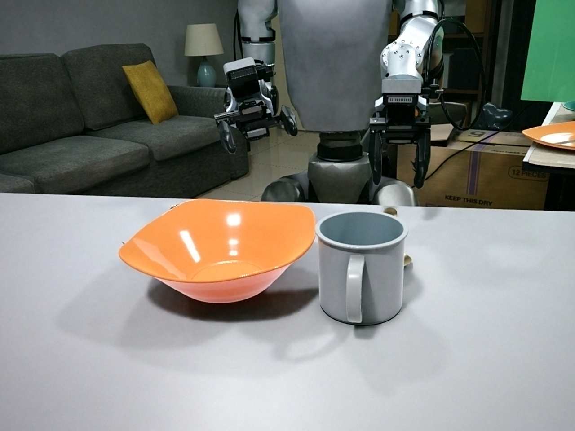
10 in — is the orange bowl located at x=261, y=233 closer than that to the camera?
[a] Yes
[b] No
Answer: [b]
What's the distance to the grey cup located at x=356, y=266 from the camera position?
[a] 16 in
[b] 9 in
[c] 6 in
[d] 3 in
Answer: [a]
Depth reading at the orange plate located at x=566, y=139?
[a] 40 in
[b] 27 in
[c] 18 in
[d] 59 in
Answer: [a]
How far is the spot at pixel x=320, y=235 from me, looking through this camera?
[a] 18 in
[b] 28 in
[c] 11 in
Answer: [a]
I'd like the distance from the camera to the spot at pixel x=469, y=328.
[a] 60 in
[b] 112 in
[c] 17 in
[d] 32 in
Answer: [c]
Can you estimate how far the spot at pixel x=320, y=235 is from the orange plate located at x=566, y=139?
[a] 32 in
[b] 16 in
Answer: [a]
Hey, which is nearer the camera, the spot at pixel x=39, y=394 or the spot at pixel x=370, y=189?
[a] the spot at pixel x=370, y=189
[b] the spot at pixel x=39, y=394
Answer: [b]
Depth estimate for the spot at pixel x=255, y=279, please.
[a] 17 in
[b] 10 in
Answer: [a]
